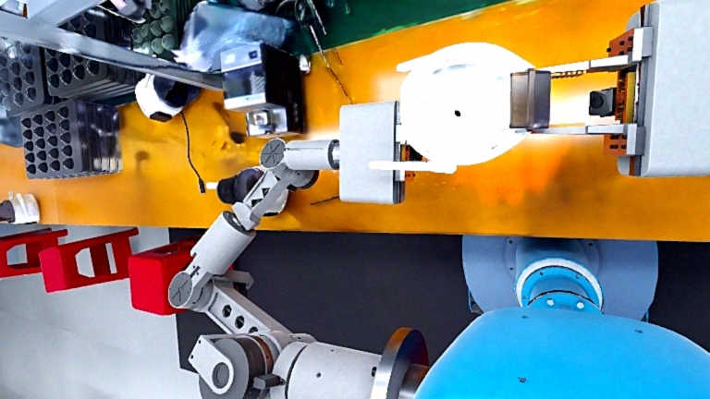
[request] Give me the depth of the surface at (676, 143). Answer in a sentence.
[reply] It's roughly 266 millimeters from the lens.
[request] From the camera's point of view, which is nearer: the surface at (114, 68) or the box located at (272, 97)? Answer in a sentence.
[reply] The box located at (272, 97) is in front.
[request] what depth is the surface at (309, 10) at
Tell me briefly.
[reply] About 769 millimeters from the camera.
